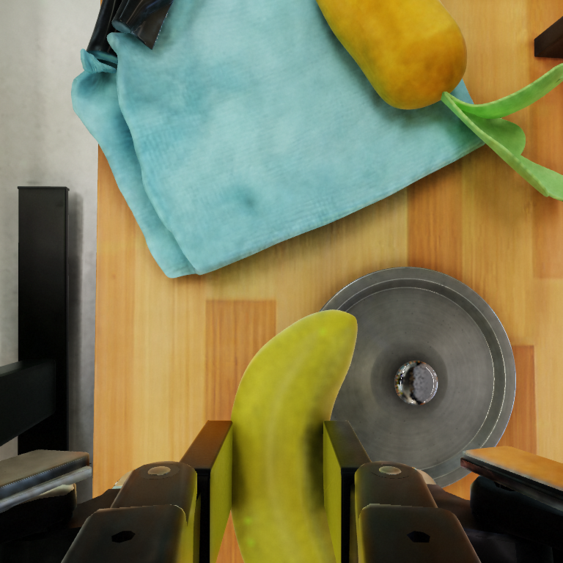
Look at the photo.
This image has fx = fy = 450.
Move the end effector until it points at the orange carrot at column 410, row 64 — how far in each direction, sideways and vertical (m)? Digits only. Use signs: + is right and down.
[+0.048, -0.126]
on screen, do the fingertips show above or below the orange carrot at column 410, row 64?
below
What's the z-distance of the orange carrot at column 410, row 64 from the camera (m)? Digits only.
0.164
